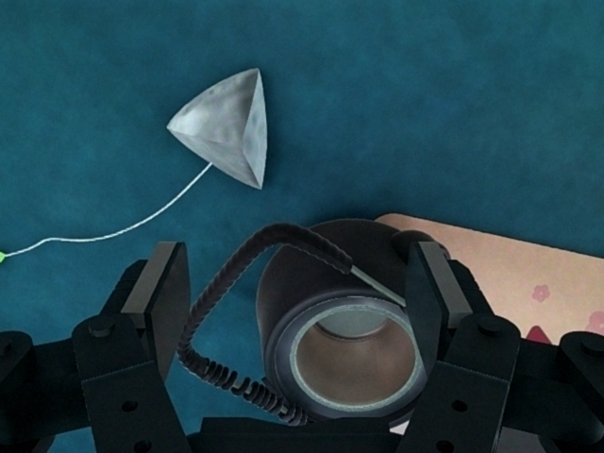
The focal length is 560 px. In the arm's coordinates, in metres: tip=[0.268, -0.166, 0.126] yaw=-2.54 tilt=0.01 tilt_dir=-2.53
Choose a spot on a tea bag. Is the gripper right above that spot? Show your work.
Tea bag: at (235, 125)
Spot straight below the gripper: (297, 145)
Error right in the image ≈ -0.026 m
Error up in the image ≈ 0.017 m
Image right, in the arm's axes = (cos(yaw), sin(yaw)) = (cos(-2.54), sin(-2.54)) = (-0.824, -0.566)
Image up, in the arm's axes = (-sin(yaw), cos(yaw)) = (0.566, -0.824)
Move = error right × image right + error up × image up = -0.026 × (-0.824, -0.566) + 0.017 × (0.566, -0.824) = (0.031, 0.001) m
Goal = tip + move = (0.268, -0.166) + (0.031, 0.001) = (0.299, -0.165) m
Length of the move = √(0.031² + 0.001²) = 0.031 m
Lined up (within 0.02 m)? 0.031 ≥ 0.02, so no
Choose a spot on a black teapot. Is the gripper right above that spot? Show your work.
Black teapot: at (374, 249)
Spot straight below the gripper: (297, 145)
Error right in the image ≈ 0.033 m
Error up in the image ≈ -0.036 m
Image right, in the arm's axes = (cos(yaw), sin(yaw)) = (cos(-2.54), sin(-2.54)) = (-0.824, -0.566)
Image up, in the arm's axes = (-sin(yaw), cos(yaw)) = (0.566, -0.824)
Move = error right × image right + error up × image up = 0.033 × (-0.824, -0.566) + (-0.036) × (0.566, -0.824) = (-0.048, 0.011) m
Goal = tip + move = (0.268, -0.166) + (-0.048, 0.011) = (0.220, -0.155) m
Length of the move = √((-0.048)² + 0.011²) = 0.049 m
Lined up (within 0.02 m)? 0.049 ≥ 0.02, so no
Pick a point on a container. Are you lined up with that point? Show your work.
Container: at (336, 343)
Spot straight below the gripper: (297, 145)
Error right in the image ≈ 0.020 m
Error up in the image ≈ -0.103 m
Image right, in the arm's axes = (cos(yaw), sin(yaw)) = (cos(-2.54), sin(-2.54)) = (-0.824, -0.566)
Image up, in the arm's axes = (-sin(yaw), cos(yaw)) = (0.566, -0.824)
Move = error right × image right + error up × image up = 0.020 × (-0.824, -0.566) + (-0.103) × (0.566, -0.824) = (-0.075, 0.074) m
Goal = tip + move = (0.268, -0.166) + (-0.075, 0.074) = (0.193, -0.092) m
Length of the move = √((-0.075)² + 0.074²) = 0.105 m
Lined up (within 0.02 m)? 0.105 ≥ 0.02, so no
